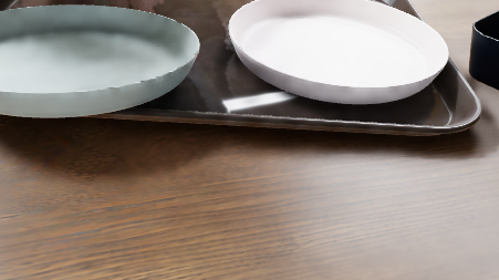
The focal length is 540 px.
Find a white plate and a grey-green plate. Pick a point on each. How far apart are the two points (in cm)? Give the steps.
White plate: at (393, 60), depth ≈ 46.2 cm
Grey-green plate: at (27, 76), depth ≈ 36.9 cm
Difference in the image plane ≈ 27.4 cm
Depth difference = 46.2 - 36.9 = 9.3 cm
Distance = sqrt(difference in the image plane^2 + depth difference^2) = sqrt(27.4^2 + 9.3^2) = 28.9 cm
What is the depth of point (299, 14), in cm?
52.9
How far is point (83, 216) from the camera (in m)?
0.284
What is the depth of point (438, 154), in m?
0.361
